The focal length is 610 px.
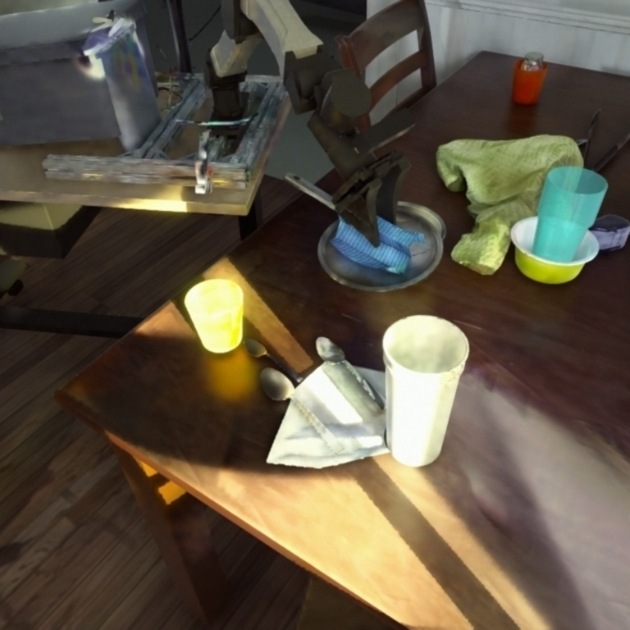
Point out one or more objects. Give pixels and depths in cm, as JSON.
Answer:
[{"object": "teal cup", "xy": [559, 225], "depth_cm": 90.9}, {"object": "tall cup", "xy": [422, 389], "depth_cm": 63.2}, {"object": "orange cup", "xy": [521, 79], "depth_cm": 143.3}, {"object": "blue towel", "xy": [390, 233], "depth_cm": 89.1}, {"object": "container", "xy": [132, 112], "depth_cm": 128.7}]

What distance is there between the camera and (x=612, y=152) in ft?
4.092

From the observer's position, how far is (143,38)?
1.344 metres

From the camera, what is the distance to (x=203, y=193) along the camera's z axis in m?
1.117

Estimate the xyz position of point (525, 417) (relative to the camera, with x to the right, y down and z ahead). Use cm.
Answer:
(27.5, 13.3, 79.1)

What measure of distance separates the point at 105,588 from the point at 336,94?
3.993 ft

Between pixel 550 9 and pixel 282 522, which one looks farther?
pixel 550 9

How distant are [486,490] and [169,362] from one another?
1.546 ft

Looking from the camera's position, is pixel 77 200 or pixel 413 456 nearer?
pixel 413 456

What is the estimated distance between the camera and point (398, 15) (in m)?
1.494

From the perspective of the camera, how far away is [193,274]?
7.375ft

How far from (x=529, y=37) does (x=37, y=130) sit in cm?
129.5

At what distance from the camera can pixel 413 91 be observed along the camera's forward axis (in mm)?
1963

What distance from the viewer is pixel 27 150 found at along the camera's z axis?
1346mm

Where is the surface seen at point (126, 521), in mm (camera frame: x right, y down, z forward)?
(-473, 519, 1522)

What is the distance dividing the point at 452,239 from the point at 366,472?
50.7 cm

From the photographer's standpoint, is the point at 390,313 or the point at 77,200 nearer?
the point at 390,313

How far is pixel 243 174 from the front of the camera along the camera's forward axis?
3.874 feet
